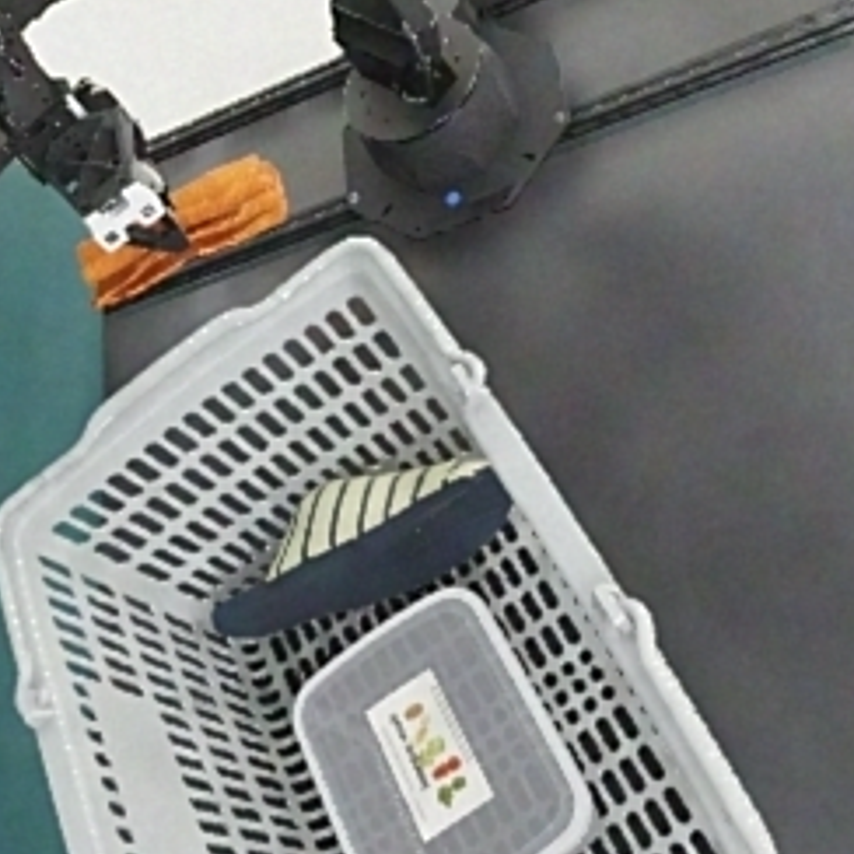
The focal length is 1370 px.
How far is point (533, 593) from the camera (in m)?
0.95
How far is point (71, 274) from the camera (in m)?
1.31
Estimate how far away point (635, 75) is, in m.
1.13
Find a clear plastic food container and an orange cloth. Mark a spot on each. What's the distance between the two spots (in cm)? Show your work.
Clear plastic food container: at (425, 701), depth: about 87.3 cm
Orange cloth: at (260, 201), depth: about 97.9 cm
Gap in the image plane: about 34.2 cm
Depth gap = 97.9 - 87.3 = 10.6 cm
Distance = sqrt(gap in the image plane^2 + depth gap^2) = sqrt(34.2^2 + 10.6^2) = 35.8 cm
